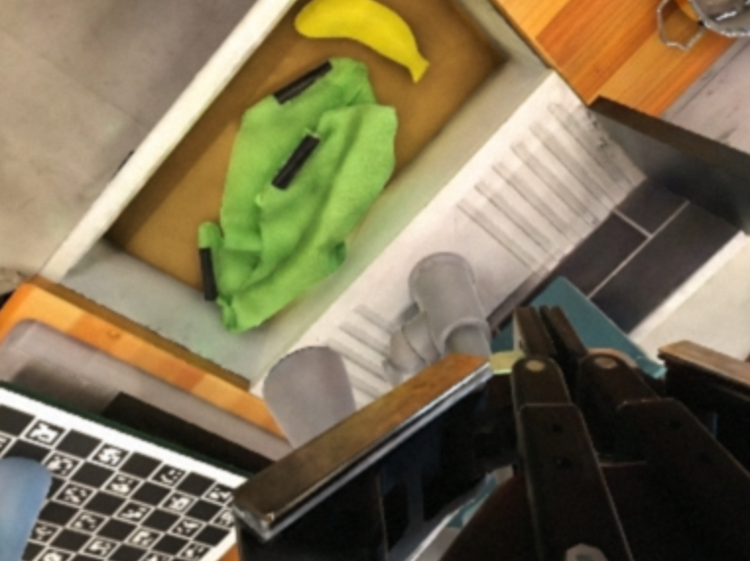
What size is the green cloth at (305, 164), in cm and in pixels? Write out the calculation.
Physical size ≈ 24.4 cm
Opposite edges: (220, 322), (362, 62)
Size in the image = √((362 - 220)² + (322 - 62)²) = 296 px
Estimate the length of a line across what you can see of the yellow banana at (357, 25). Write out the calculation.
Physical size ≈ 8.3 cm
Opposite edges: (307, 4), (417, 51)
Size in the image = √((417 - 307)² + (51 - 4)²) = 120 px
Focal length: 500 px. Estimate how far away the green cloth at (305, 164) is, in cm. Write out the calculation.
Depth = focal length × physical size / size in the image = 500 × 24.4 / 296 = 41.2 cm
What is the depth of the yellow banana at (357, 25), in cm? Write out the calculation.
Depth = focal length × physical size / size in the image = 500 × 8.3 / 120 = 34.6 cm
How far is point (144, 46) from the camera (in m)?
0.77
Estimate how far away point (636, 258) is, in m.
0.34
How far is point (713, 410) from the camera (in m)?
0.11
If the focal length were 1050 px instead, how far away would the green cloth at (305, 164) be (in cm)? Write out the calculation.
Depth = focal length × physical size / size in the image = 1050 × 24.4 / 296 = 86.6 cm
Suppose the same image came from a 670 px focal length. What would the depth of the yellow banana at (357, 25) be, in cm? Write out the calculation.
Depth = focal length × physical size / size in the image = 670 × 8.3 / 120 = 46.3 cm
